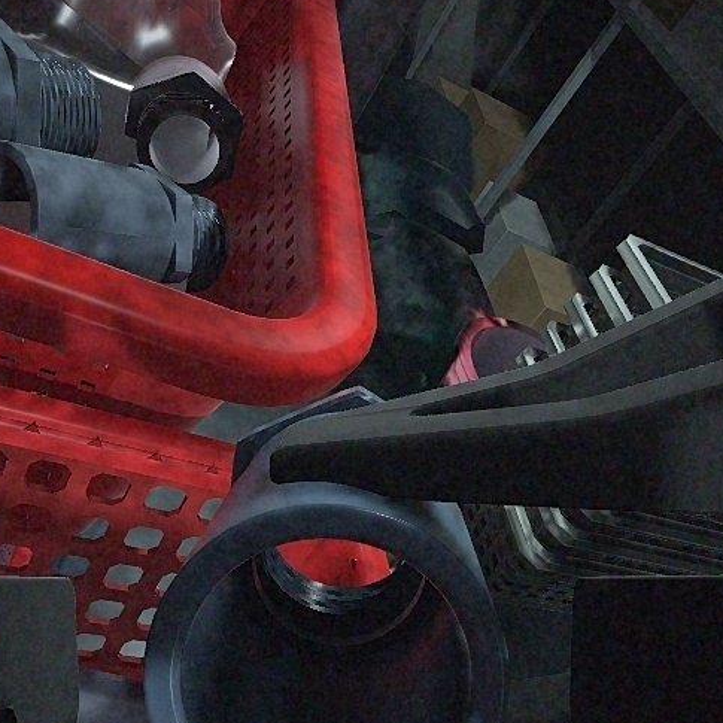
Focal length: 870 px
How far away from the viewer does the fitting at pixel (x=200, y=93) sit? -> 251 mm.
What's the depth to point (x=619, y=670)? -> 68 mm.
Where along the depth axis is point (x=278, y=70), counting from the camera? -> 281 mm.
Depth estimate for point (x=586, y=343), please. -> 110 mm.
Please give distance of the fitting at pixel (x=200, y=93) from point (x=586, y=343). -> 176 mm.
